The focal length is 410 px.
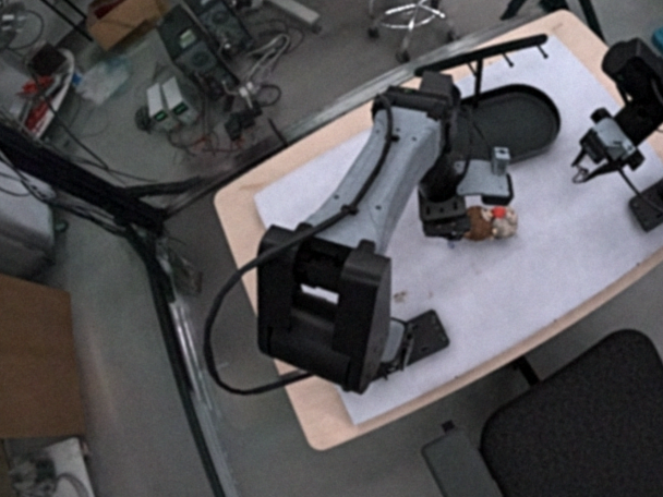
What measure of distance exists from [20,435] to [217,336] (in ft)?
3.175

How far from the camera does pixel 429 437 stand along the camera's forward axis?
3.897 feet

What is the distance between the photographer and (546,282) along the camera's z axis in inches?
25.30

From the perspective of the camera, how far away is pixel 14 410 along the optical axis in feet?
4.017

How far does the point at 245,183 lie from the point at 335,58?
1.093m

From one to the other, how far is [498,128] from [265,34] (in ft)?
5.003

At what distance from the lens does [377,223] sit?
289 millimetres

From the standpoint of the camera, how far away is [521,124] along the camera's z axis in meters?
0.725

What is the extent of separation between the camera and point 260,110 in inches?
66.67

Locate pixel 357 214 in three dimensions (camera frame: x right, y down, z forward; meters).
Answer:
(0.018, -0.025, 0.293)

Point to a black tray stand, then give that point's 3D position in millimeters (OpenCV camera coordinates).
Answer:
(523, 113), at (385, -269, 729)

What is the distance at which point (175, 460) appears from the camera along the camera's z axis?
1395 mm

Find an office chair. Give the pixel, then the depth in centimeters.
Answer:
(557, 469), 69.8 centimeters

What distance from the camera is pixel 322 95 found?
1.659 meters

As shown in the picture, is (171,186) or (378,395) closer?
(378,395)

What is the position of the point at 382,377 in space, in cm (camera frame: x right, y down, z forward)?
(8.6, 21.4, 65.8)

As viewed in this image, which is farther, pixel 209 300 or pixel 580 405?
pixel 209 300

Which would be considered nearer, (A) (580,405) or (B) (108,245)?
(A) (580,405)

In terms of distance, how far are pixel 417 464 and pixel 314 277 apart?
1134 millimetres
